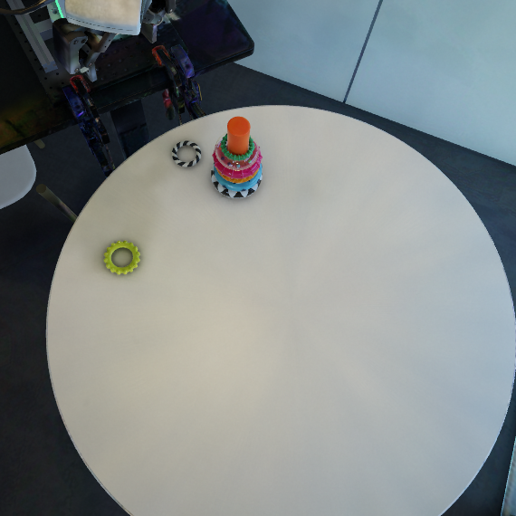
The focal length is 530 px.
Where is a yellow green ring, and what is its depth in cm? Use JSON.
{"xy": [134, 248], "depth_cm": 103.3}
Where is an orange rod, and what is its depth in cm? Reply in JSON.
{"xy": [241, 131], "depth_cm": 93.2}
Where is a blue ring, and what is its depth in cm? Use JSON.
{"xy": [232, 185], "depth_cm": 105.4}
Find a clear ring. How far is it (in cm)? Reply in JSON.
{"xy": [231, 163], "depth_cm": 99.1}
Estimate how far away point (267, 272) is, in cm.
105.7
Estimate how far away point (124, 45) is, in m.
1.138
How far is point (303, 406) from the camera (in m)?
0.983
